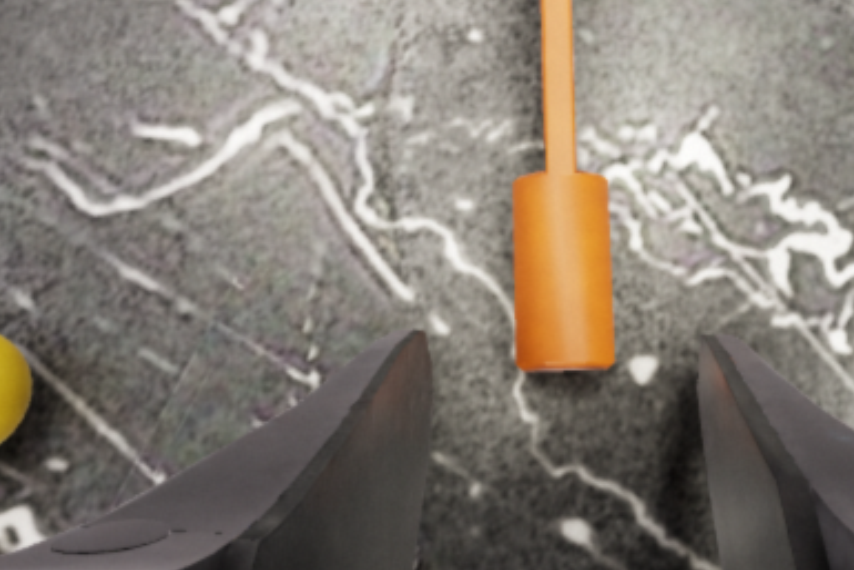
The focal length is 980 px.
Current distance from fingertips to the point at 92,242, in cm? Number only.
8.0
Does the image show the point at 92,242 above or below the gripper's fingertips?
above
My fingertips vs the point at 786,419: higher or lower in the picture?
higher
